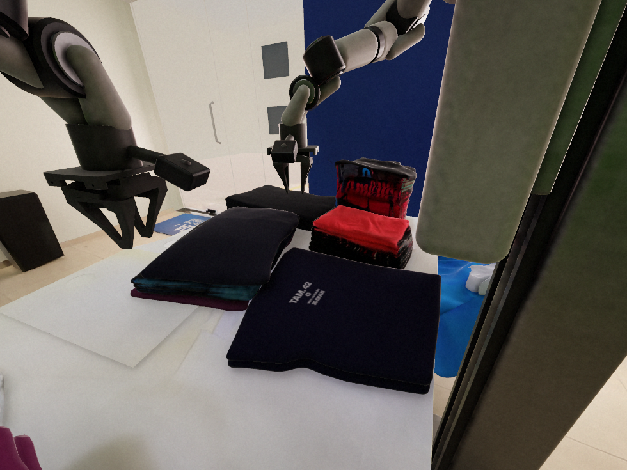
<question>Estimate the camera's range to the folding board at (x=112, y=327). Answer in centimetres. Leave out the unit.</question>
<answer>32.1</answer>
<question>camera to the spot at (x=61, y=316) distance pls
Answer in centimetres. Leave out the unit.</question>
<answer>34.2</answer>
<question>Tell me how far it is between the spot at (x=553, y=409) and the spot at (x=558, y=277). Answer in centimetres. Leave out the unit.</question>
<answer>20.1</answer>
